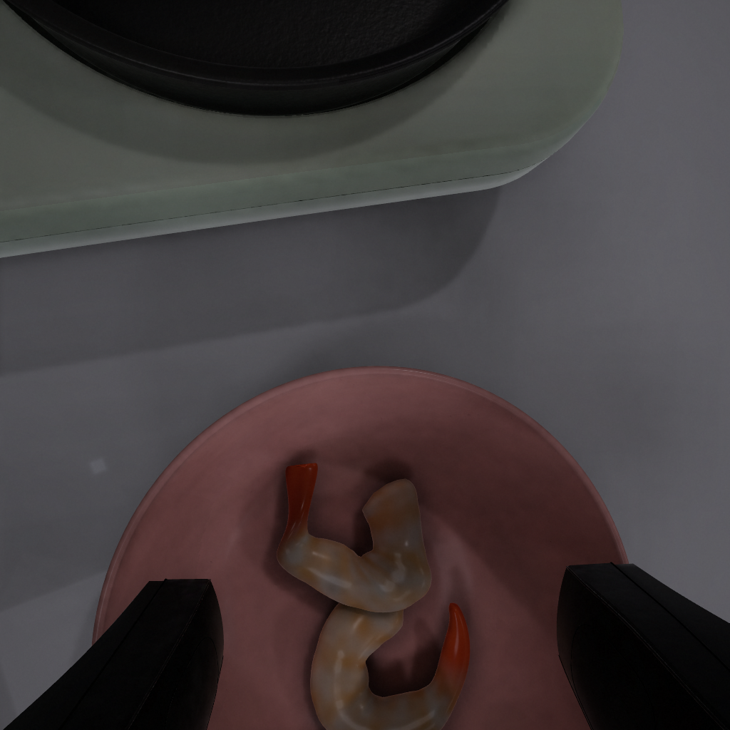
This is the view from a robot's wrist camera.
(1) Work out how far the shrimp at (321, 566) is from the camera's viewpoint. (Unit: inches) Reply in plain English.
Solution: The shrimp at (321, 566) has a depth from the camera of 6.7 inches.
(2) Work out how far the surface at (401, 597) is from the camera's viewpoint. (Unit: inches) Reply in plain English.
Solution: The surface at (401, 597) has a depth from the camera of 6.5 inches.
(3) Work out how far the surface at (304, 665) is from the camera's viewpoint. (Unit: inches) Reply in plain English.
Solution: The surface at (304, 665) has a depth from the camera of 7.1 inches.
